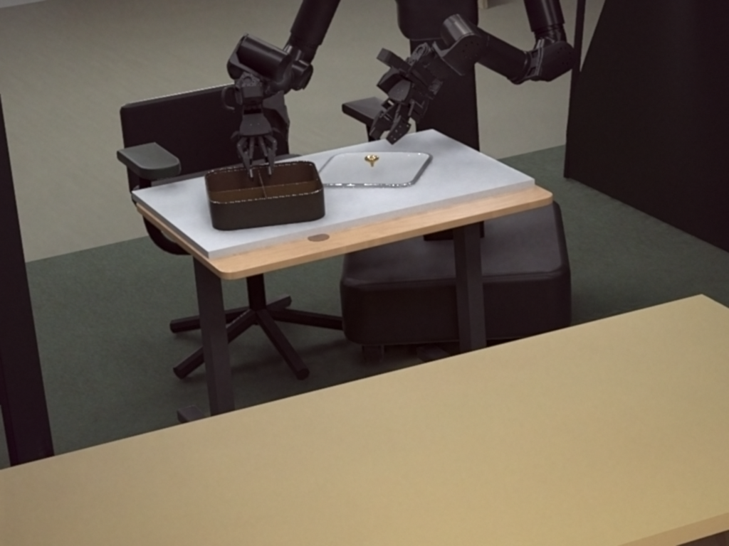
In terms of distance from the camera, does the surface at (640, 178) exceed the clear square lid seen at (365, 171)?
Yes.
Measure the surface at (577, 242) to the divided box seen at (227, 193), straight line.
About 5.5 feet.
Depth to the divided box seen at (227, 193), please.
About 14.1 feet.
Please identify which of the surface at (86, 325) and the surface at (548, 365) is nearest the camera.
The surface at (548, 365).
